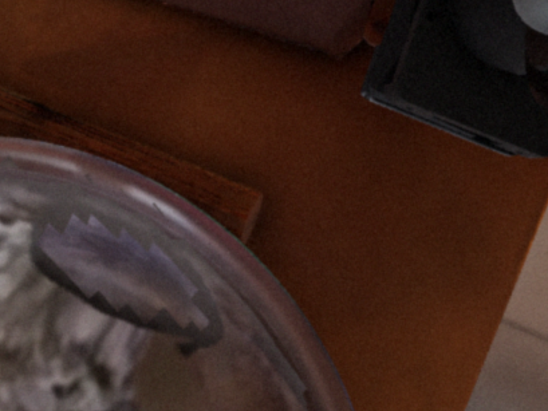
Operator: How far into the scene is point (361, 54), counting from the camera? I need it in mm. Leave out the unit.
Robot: 498
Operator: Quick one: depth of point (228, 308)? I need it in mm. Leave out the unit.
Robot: 441
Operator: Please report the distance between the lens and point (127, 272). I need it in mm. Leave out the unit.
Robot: 477
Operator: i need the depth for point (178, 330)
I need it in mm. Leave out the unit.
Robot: 481
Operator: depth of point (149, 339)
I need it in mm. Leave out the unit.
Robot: 480
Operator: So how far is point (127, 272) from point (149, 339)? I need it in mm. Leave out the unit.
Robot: 30
